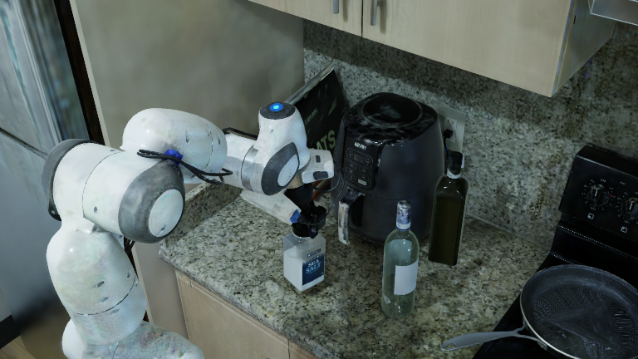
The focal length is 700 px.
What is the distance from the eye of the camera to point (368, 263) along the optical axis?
174.1 centimetres

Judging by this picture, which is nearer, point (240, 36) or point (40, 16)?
point (40, 16)

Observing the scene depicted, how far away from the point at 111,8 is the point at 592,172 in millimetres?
1059

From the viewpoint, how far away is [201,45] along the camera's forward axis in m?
1.65

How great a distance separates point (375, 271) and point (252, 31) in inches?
26.65

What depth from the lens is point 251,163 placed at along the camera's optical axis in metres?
1.29

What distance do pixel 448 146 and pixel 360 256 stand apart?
0.36 m

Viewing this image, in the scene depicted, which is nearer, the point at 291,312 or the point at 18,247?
the point at 291,312

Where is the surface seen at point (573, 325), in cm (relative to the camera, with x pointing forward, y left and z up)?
(148.6, -54.0, -30.9)

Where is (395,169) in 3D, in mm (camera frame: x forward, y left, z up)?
(1632, -179, 24)

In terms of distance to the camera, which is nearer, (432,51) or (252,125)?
(432,51)

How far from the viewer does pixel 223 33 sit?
5.567 feet

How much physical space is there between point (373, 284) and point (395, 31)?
2.052 ft

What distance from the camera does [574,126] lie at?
5.116 feet

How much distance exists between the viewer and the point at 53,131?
1481 mm

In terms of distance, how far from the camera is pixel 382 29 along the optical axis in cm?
138.5

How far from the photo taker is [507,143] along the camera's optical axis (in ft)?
5.57
